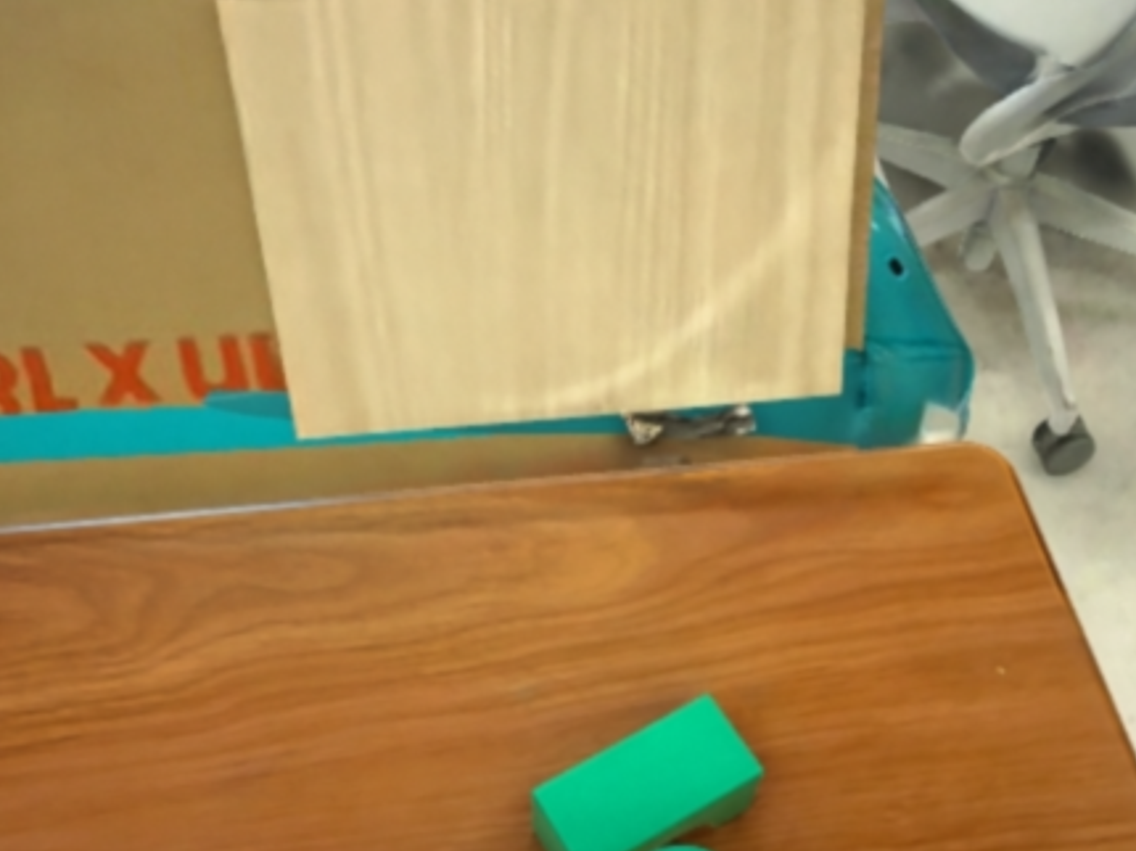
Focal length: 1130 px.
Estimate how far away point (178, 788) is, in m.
0.337
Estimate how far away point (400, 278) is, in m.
0.413
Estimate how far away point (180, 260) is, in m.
0.400
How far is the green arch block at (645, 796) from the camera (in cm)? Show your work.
Actual size ≈ 3.1 cm
Opposite edges: (615, 745), (672, 840)
Size in pixels = √((672 - 615)² + (840 - 745)²) = 111 px
Distance from the camera = focal length × actual size / size in pixels = 1130 × 3.1 / 111 = 31.6 cm
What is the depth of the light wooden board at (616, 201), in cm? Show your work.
Actual size ≈ 21.6 cm
Opposite edges: (256, 218), (852, 191)
Size in pixels = √((852 - 256)² + (218 - 191)²) = 597 px
Distance from the camera = focal length × actual size / size in pixels = 1130 × 21.6 / 597 = 40.9 cm
